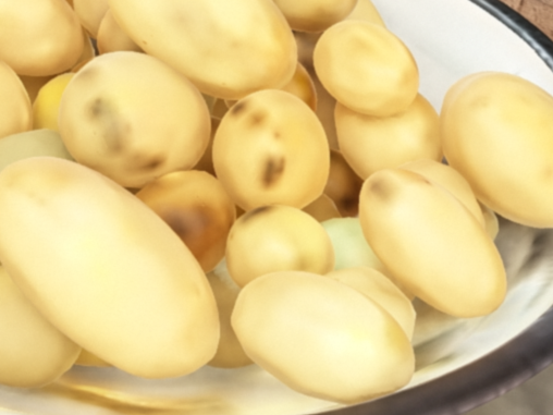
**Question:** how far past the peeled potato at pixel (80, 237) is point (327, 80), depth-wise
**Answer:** About 106 millimetres

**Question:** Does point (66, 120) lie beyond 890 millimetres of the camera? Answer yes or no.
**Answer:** No

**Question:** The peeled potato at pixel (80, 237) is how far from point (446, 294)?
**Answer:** About 142 millimetres

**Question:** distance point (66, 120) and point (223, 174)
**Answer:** About 70 millimetres

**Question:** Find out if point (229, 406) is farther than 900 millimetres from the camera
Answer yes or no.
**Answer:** No

